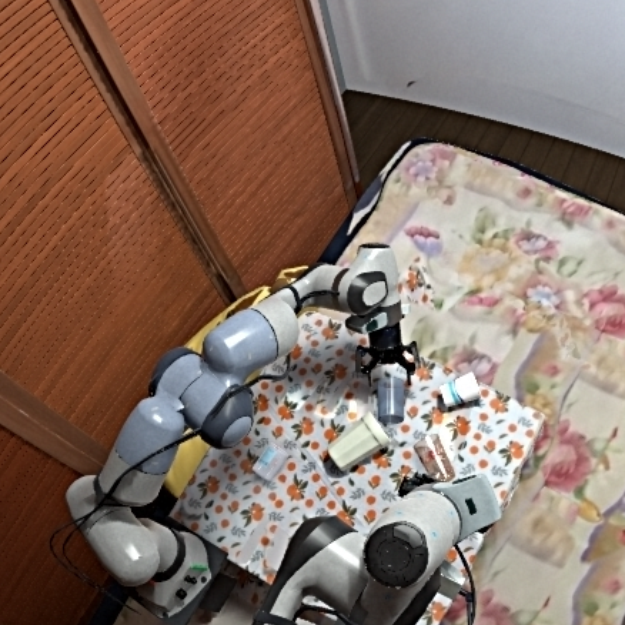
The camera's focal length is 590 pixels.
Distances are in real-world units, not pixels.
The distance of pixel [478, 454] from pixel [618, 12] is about 6.6ft.
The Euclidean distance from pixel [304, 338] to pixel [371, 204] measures 2.6ft.
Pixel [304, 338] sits 5.2ft from the camera.
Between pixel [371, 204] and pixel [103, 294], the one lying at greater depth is pixel [371, 204].
